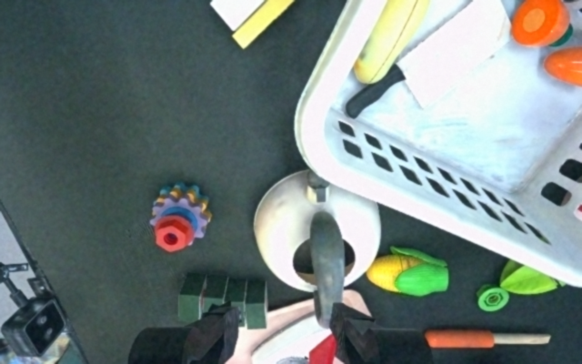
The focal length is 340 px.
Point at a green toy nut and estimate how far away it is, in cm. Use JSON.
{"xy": [496, 299], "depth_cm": 39.6}
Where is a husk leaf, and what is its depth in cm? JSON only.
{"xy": [426, 257], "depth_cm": 35.0}
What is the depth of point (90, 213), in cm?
34.6
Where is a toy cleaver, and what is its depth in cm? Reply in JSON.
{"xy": [436, 64], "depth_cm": 28.6}
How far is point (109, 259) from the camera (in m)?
0.370
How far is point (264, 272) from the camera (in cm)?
38.3
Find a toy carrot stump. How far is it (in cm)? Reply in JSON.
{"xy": [527, 25], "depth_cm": 26.5}
